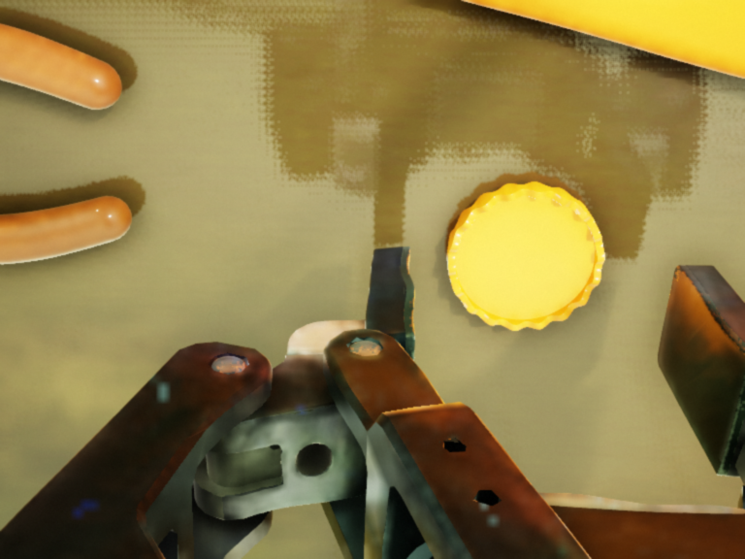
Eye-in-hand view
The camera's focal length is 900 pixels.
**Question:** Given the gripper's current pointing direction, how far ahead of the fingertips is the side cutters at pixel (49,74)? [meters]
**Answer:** 0.005 m.

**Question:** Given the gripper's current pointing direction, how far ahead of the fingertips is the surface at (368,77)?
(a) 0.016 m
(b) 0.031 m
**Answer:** (a)

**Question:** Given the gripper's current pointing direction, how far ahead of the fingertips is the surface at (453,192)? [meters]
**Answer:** 0.018 m.

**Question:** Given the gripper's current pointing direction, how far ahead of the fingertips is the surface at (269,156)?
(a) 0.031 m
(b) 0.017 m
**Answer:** (b)

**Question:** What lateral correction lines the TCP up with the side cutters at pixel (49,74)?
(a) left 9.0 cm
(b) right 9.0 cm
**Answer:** (a)

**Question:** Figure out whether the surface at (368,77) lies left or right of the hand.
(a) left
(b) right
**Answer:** (a)

